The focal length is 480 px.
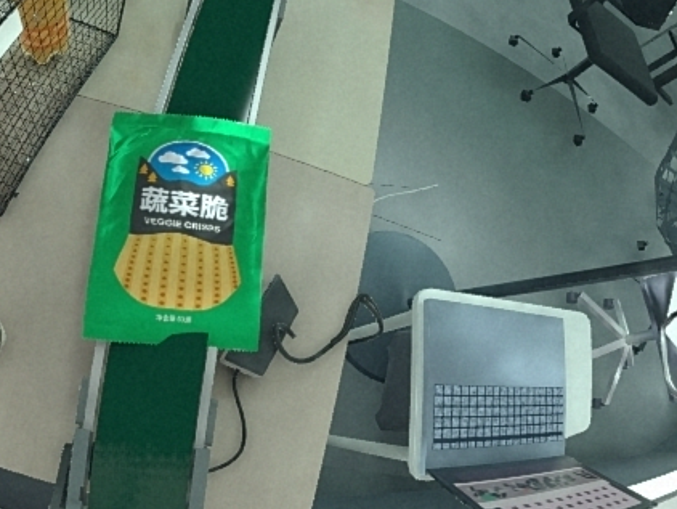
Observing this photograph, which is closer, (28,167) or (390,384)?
(28,167)

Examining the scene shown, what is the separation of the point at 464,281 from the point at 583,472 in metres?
0.925

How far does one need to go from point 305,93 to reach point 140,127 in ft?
0.825

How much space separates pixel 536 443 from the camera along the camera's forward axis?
0.793 meters

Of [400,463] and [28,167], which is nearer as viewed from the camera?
[28,167]

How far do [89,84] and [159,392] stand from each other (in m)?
0.366

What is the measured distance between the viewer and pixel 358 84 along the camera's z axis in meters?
0.629

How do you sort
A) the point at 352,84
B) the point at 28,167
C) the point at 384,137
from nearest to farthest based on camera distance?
the point at 28,167, the point at 352,84, the point at 384,137

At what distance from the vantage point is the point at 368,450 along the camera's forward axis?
0.924 meters

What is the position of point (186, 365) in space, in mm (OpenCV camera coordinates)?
(-123, 90, 366)

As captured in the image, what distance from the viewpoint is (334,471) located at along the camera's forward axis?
4.052ft

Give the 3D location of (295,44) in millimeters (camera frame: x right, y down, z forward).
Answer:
(-53, -289, 608)

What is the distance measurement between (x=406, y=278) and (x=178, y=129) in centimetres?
110.7

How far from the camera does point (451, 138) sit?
177.6 centimetres

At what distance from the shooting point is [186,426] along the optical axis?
351mm

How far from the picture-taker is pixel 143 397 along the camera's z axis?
34.4cm

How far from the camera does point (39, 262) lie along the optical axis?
0.404 m
